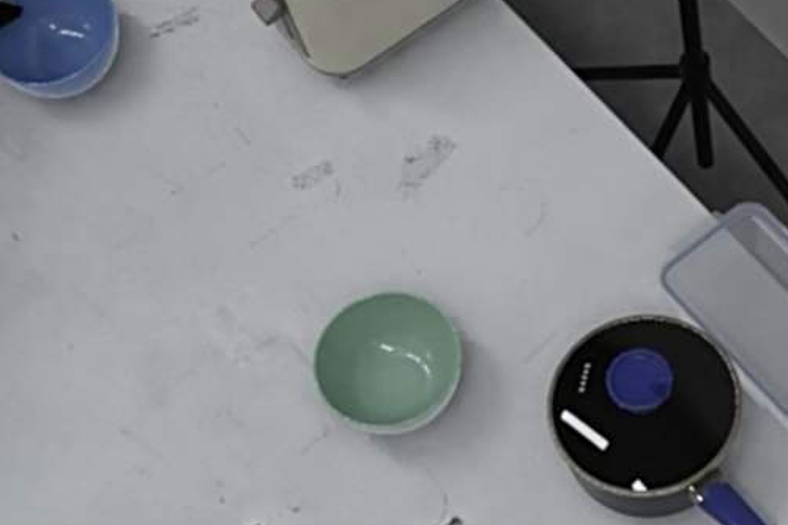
In terms of depth, which comes first from the camera: the cookware seen at 683,412 or the blue bowl seen at 51,41? Answer: The cookware, I think.
Length of the straight line joining the green bowl seen at 399,352 and the cookware seen at 683,412? Answer: 0.29 metres or so.
Tell me the width of the cookware seen at 683,412 in the real world. Answer: I'd estimate 0.16 metres.
Tell me how far it is between the blue bowl seen at 51,41 and the dark blue saucepan seen at 747,522. Answer: I'd say 0.88 metres.
Checking: how far is the green bowl seen at 399,352 from my camera right now? Answer: It's roughly 1.75 metres from the lens.
In this picture, how far from the camera is the dark blue saucepan? Answer: It's roughly 1.56 metres from the lens.
